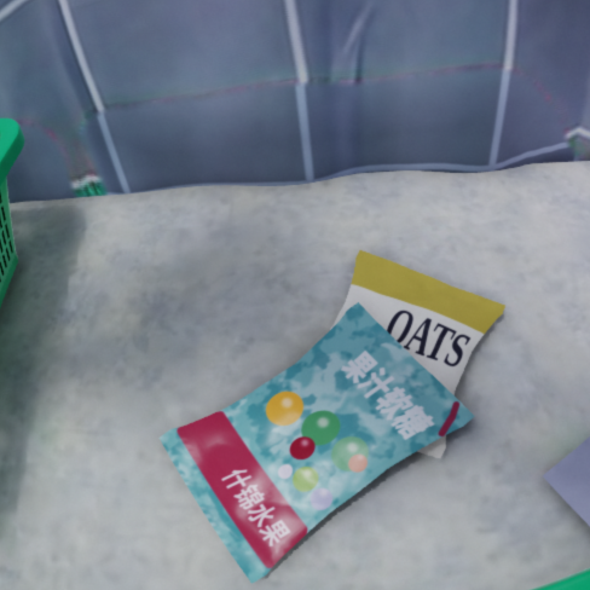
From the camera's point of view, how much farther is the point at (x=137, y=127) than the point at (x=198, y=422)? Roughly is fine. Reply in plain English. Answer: It's 0.08 m farther away.
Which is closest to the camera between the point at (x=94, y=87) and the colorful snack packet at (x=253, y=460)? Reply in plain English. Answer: The colorful snack packet at (x=253, y=460) is the nearer one.
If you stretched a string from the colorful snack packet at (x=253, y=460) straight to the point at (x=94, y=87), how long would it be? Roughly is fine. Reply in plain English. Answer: Just about 0.27 m.
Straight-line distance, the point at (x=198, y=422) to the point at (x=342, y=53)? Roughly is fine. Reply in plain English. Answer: Roughly 0.24 m.
